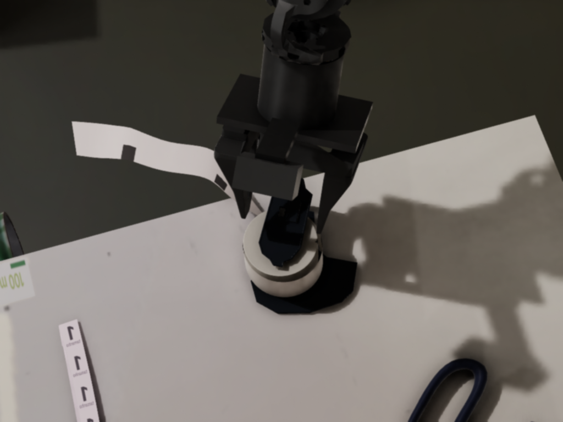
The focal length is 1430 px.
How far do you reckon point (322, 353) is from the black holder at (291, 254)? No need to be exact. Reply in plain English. Around 8 cm, point to point.
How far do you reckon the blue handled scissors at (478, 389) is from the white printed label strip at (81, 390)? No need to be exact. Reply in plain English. Around 30 cm, point to point.
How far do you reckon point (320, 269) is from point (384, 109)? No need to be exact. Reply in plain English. Around 115 cm, point to point.
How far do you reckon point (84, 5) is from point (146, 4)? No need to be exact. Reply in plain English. Around 10 cm, point to point.
